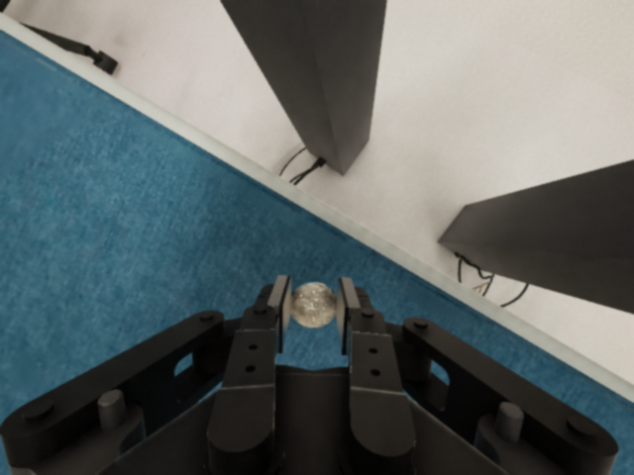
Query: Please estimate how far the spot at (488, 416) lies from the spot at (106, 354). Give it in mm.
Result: 276
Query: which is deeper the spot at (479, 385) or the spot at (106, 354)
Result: spot at (106, 354)
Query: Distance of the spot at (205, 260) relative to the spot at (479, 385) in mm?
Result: 199
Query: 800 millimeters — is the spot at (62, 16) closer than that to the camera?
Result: no
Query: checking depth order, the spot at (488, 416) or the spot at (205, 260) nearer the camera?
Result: spot at (488, 416)
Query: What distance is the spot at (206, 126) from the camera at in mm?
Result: 1022
